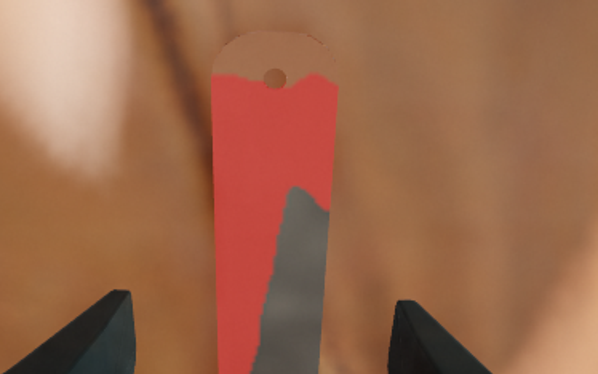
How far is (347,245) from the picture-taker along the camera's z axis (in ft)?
0.455

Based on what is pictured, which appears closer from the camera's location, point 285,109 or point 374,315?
point 285,109

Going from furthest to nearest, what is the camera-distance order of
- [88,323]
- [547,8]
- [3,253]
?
1. [3,253]
2. [547,8]
3. [88,323]

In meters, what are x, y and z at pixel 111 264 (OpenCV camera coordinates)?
(-0.037, 0.015, 0.140)

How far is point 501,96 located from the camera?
124 millimetres

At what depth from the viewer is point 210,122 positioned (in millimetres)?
125

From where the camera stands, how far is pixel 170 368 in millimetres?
154

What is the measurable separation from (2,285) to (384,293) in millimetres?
76

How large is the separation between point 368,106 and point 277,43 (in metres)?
0.020

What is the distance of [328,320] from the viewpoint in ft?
0.486

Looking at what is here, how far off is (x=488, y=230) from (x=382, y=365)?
39 mm

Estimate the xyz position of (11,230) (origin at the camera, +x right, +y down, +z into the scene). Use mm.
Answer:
(-55, 8, 135)

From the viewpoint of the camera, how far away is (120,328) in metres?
0.105

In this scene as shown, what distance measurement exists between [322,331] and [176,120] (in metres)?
0.055

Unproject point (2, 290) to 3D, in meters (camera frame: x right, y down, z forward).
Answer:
(-0.060, 0.021, 0.142)

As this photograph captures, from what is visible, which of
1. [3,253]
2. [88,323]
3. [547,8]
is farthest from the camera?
[3,253]

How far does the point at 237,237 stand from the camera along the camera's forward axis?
13.5 centimetres

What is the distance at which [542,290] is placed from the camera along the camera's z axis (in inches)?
5.72

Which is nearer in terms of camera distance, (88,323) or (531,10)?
(88,323)

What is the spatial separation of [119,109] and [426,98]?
0.053 meters

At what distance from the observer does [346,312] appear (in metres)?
0.147

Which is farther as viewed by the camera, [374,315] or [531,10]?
[374,315]
